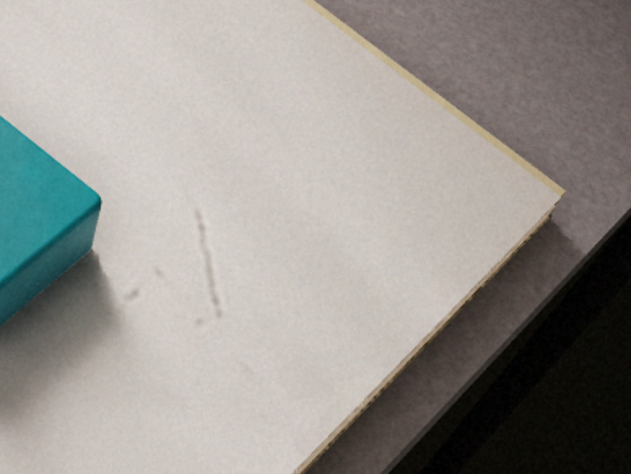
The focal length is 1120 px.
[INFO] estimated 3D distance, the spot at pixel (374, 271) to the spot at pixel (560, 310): 18.9 cm
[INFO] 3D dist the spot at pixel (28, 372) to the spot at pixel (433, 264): 10.7 cm
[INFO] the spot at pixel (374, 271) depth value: 27.9 cm
